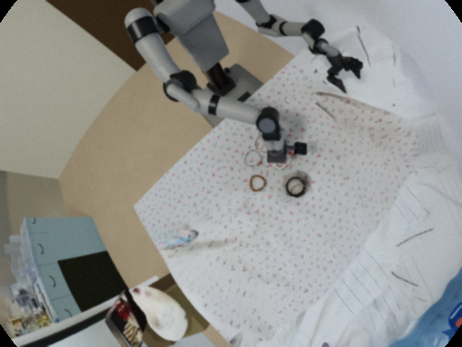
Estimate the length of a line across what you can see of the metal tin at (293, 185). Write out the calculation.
Actual size ~ 10.7 cm
Endpoints: (282, 185), (308, 185)
Size in pixels = 308 - 282 = 26 px
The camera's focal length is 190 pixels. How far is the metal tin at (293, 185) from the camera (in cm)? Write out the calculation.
Distance from the camera = focal length * actual size / size in pixels = 190 * 10.7 / 26 = 78.2 cm
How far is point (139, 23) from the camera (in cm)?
37.0
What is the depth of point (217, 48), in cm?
71.8
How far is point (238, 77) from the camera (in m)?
1.245
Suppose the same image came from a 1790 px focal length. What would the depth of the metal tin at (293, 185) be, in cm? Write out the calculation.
Distance from the camera = focal length * actual size / size in pixels = 1790 * 10.7 / 26 = 736.7 cm
